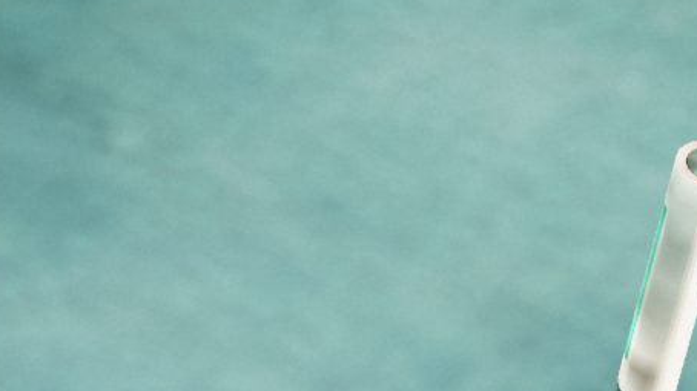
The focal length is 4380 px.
Prompt: I'd like the distance from the camera to the spot at <56, 126>. (in metres) Round it. Reply in plain English.
Response: About 1.3 m from the camera.

Prompt: How far off is the spot at <350, 29> from the spot at <56, 126>, in metres? Round it. Reply in plain English.
Response: roughly 0.1 m

Prompt: If I drew a straight line from the spot at <22, 40> to the spot at <556, 335>, how long would it be, in metres? Round it. Reply in plain English.
Response: Estimated: 0.2 m.

Prompt: Depth to the spot at <556, 335>, please. (in metres) Round it. Reply in plain English.
Response: Roughly 1.3 m from the viewpoint.

